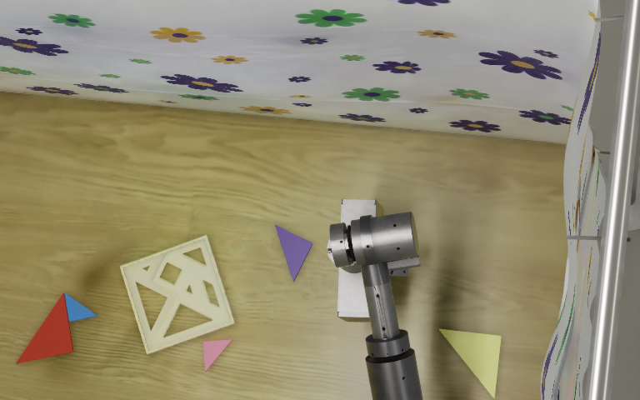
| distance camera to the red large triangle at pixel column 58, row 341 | 7.8 ft |
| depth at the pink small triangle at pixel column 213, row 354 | 7.7 ft |
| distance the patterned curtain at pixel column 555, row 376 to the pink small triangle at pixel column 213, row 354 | 3.0 ft |
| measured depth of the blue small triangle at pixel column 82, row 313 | 7.8 ft |
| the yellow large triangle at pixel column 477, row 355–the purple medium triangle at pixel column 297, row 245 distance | 0.9 ft |
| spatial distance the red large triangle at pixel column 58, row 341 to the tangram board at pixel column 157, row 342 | 0.5 ft |
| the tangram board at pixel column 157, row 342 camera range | 7.7 ft |
